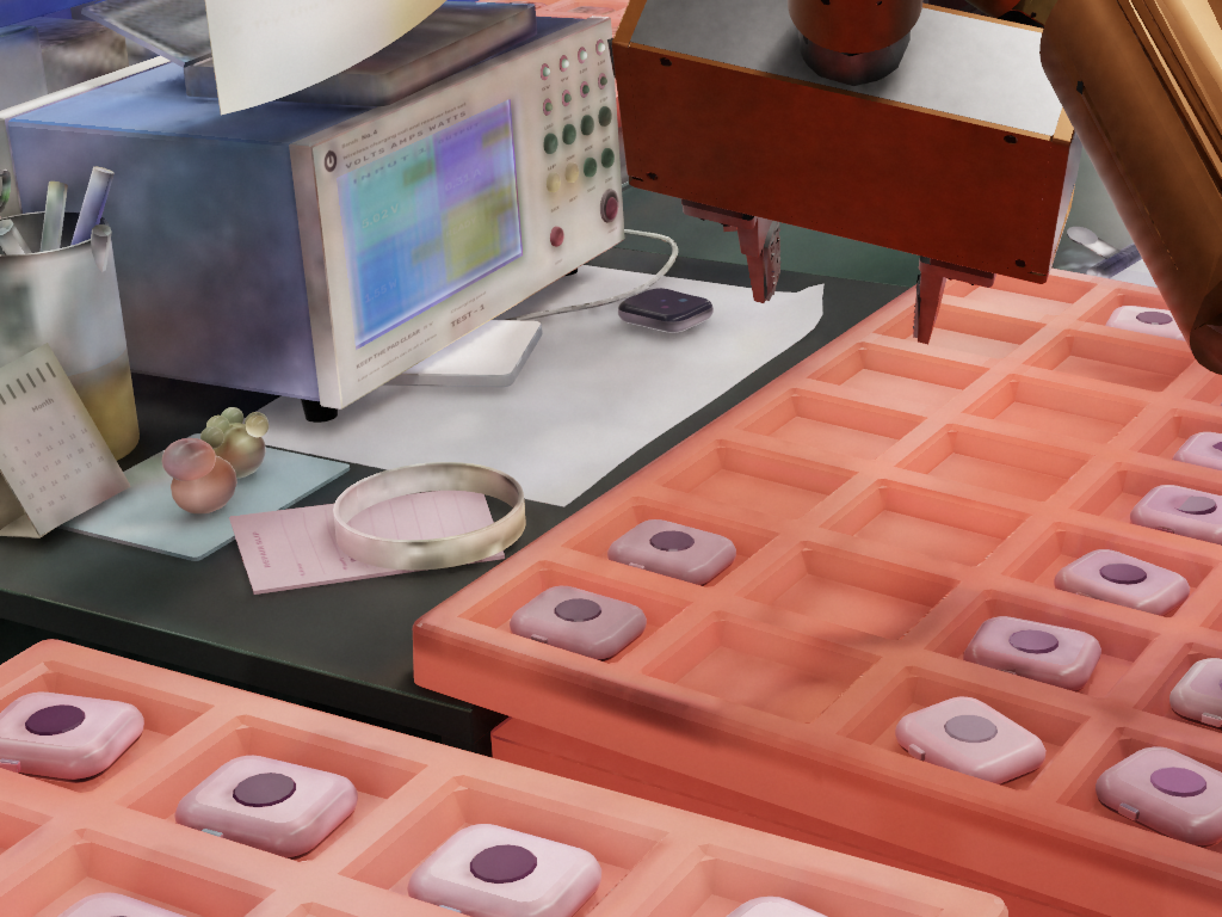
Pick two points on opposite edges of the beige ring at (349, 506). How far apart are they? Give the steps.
True span: about 8.1 cm
Edge pixels: (335, 525), (524, 506)
Apparent span = sqrt((524 - 335)^2 + (525 - 506)^2) = 190 px
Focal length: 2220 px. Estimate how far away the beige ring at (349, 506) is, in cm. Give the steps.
Depth = focal length * true span / apparent span = 2220 * 8.1 / 190 = 94.6 cm
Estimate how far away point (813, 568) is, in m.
0.888
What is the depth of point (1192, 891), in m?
0.683
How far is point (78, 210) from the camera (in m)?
1.101
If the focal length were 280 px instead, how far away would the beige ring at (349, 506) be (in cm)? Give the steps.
Depth = focal length * true span / apparent span = 280 * 8.1 / 190 = 11.9 cm
